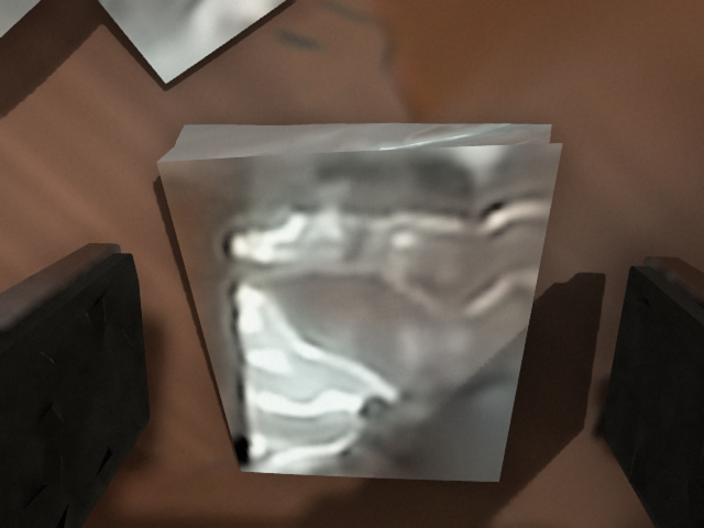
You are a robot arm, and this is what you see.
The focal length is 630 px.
Prompt: The spot at column 504, row 352: how do the jaws need to move on all three axes to get there?
Response: 0.7 inches right, then 0.2 inches down, then 0.3 inches forward

Prompt: pointing line of jaws within 1.3 inches of the spot at column 433, row 237
Response: Yes

Prompt: Give me the in-plane correction for aiming the gripper at the spot at column 340, row 261.
Response: 0.2 inches left, then 0.4 inches up

Prompt: In this image, how far are the gripper's fingertips from the silvery plastic sleeve at column 399, row 307?
Response: Approximately 0.3 inches

Prompt: Robot, how far forward along the approach axis is the spot at column 340, row 261 from your fingertips?
Response: Approximately 0.2 inches

